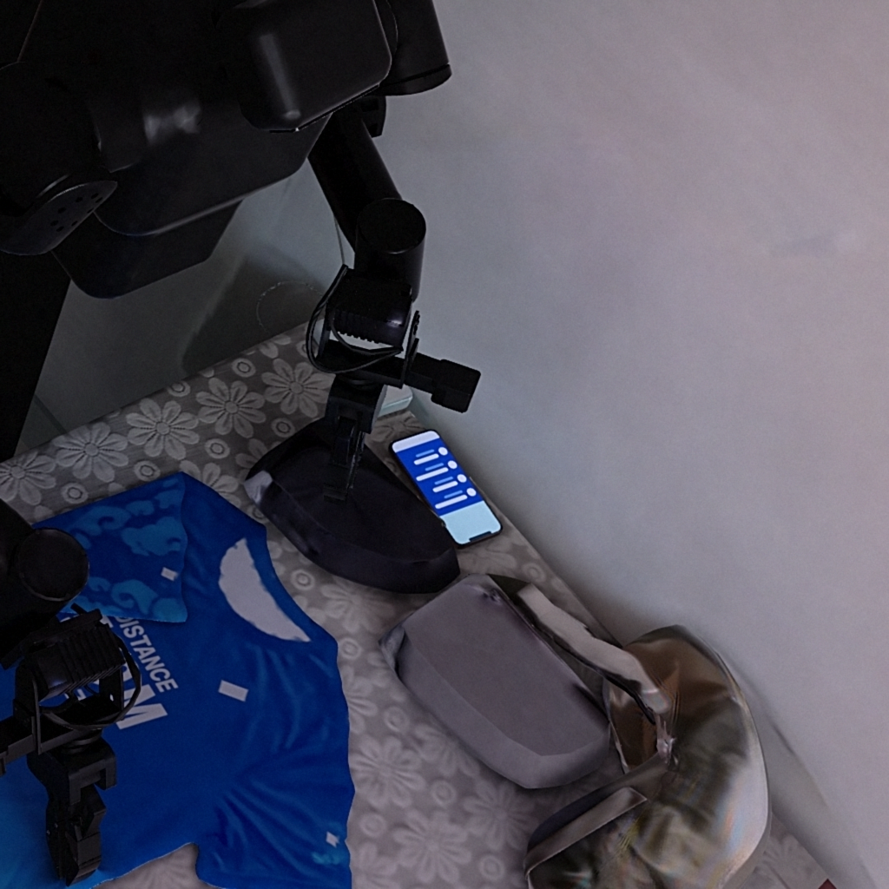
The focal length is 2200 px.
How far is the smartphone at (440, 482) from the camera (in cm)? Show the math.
Actual size ≈ 17.0 cm
Endpoints: (408, 435), (482, 542)
Size in pixels = √((482 - 408)² + (542 - 435)²) = 130 px
Distance from the camera = focal length · actual size / size in pixels = 2200 · 17.0 / 130 = 287.7 cm
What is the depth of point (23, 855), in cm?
223.1
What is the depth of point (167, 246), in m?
2.20
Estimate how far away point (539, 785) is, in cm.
248.7
